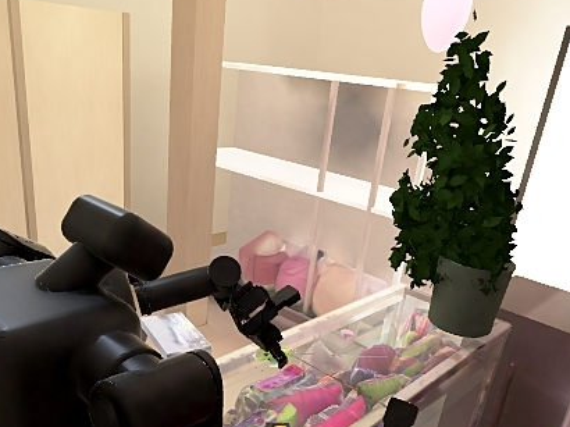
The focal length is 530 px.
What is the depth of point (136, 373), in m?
0.593
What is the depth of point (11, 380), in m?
0.594
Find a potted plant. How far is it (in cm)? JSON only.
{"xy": [438, 246], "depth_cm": 171.4}
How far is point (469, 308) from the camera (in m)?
1.697
